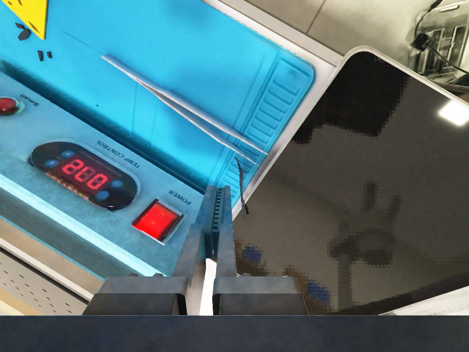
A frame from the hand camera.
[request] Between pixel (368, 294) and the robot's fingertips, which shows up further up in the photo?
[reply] the robot's fingertips
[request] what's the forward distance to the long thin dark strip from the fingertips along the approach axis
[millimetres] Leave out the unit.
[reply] 33
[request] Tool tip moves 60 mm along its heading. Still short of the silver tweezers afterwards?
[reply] nope
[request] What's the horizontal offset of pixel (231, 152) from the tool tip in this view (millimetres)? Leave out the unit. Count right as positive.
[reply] +8
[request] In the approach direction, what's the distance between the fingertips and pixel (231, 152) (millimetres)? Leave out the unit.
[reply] 34
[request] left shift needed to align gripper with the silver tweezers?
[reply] yep
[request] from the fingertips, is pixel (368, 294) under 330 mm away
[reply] yep
